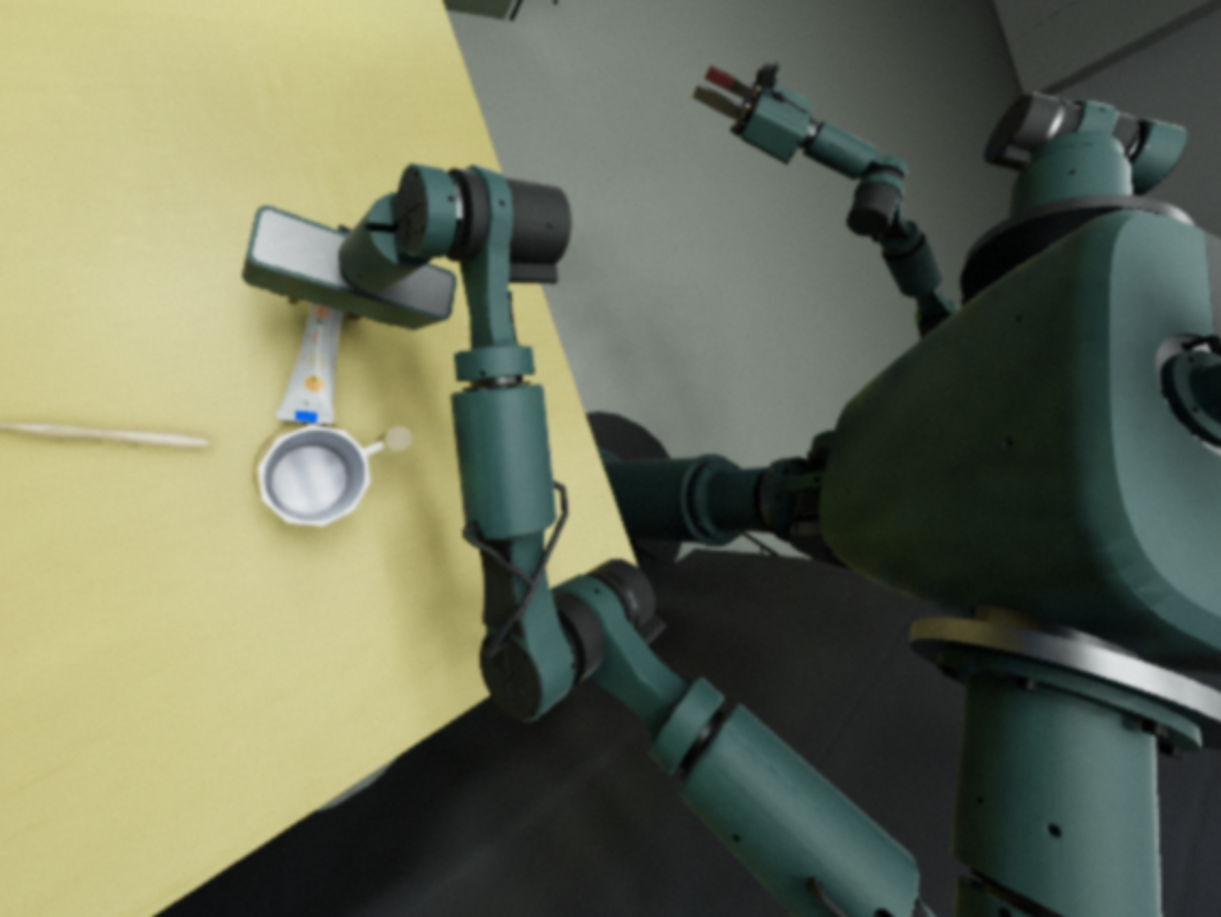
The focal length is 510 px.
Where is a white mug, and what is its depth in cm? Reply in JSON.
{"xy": [324, 459], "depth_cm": 52.0}
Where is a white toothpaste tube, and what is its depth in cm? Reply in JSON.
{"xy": [313, 399], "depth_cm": 50.9}
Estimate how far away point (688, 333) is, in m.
1.859
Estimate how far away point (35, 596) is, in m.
0.411
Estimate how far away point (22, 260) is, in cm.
43.8
